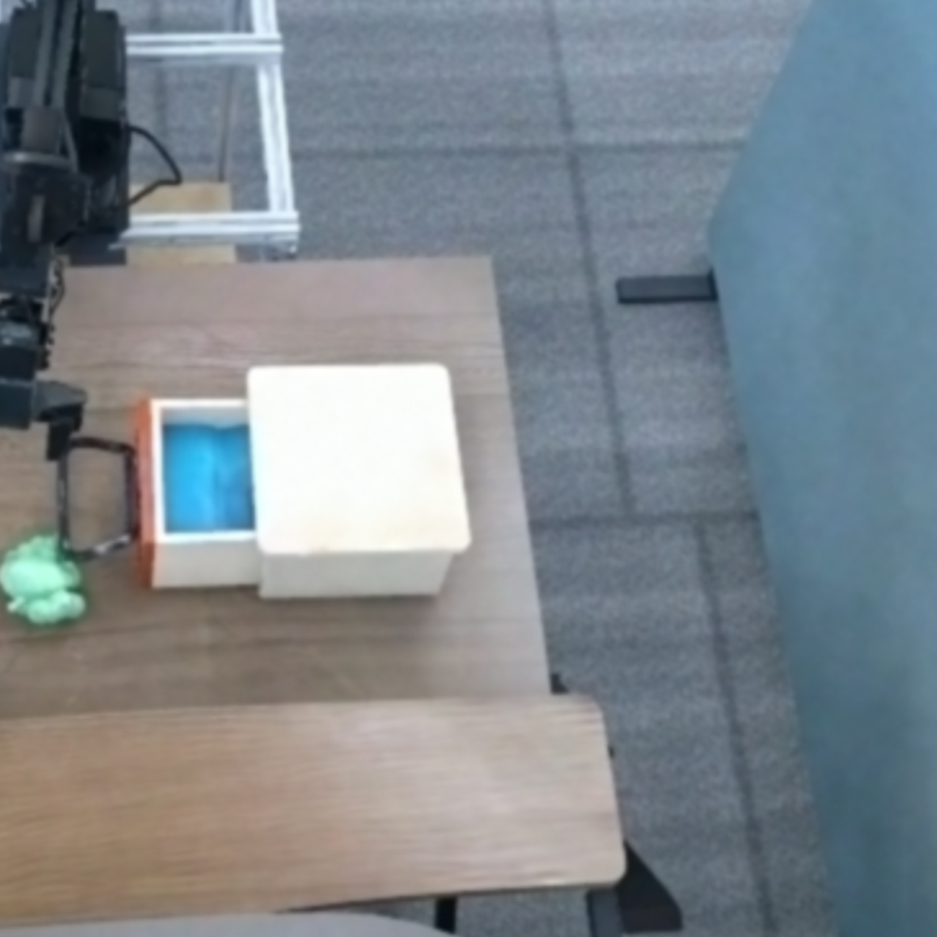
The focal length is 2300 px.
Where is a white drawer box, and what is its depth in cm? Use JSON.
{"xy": [379, 454], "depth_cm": 169.5}
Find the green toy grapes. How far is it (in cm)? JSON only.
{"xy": [37, 570], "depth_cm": 169.1}
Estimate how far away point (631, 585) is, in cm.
257.3
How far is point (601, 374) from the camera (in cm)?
269.3
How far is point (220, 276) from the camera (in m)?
1.87
